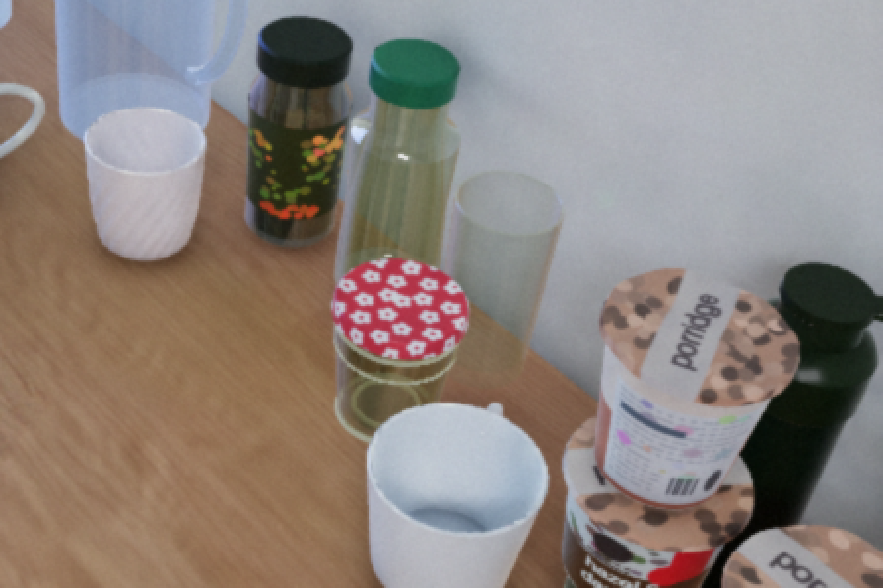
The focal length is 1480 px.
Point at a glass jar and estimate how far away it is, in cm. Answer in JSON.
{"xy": [407, 296], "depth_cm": 88.3}
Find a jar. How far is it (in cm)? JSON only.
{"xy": [296, 123], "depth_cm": 98.6}
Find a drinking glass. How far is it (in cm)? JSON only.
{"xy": [503, 316], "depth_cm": 92.4}
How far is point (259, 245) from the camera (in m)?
1.056
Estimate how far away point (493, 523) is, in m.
0.856
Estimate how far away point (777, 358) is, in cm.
65.7
